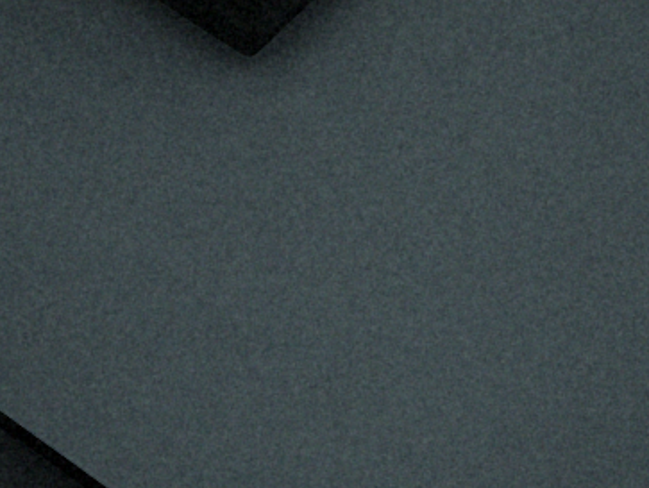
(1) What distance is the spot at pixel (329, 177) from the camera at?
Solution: 56.0 centimeters.
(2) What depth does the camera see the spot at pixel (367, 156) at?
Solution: 56.3 centimeters.
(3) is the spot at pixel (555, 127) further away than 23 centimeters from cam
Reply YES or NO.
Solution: YES.
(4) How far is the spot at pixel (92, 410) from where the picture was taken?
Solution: 53.4 centimeters.
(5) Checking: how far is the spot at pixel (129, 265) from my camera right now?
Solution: 54.9 centimeters.
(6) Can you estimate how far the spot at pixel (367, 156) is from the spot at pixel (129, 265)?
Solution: 4.5 centimeters.
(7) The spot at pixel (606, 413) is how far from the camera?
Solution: 53.8 centimeters.
